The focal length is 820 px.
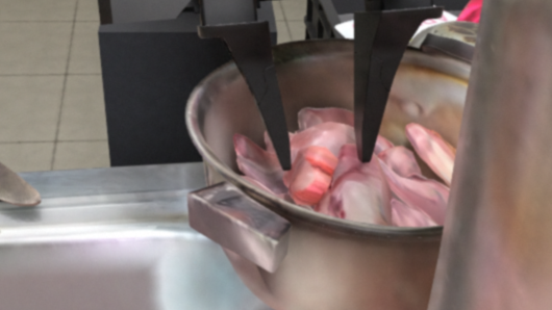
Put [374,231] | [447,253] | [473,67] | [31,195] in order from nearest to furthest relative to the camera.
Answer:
[473,67] < [447,253] < [374,231] < [31,195]

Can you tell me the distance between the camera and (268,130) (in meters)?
0.372

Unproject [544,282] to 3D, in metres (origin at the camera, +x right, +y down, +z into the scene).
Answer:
(0.075, 0.036, 0.231)

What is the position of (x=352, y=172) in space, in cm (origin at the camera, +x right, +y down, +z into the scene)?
(3.6, 0.8, 38.8)

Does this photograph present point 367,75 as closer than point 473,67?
No

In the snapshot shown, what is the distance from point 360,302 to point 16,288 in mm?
205

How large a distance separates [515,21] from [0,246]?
0.320 metres

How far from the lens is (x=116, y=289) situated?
45.9cm

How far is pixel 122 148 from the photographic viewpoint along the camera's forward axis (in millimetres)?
702

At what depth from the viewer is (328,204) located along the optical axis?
39.2cm

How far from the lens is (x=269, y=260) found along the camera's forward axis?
0.320m

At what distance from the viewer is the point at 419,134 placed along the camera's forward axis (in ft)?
1.423

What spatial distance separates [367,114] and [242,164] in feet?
0.233

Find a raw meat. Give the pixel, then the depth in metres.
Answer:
[417,133], 0.434 metres

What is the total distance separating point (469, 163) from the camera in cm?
24.1

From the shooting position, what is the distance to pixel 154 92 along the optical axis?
0.674 meters

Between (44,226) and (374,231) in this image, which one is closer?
(374,231)

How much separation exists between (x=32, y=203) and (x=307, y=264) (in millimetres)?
162
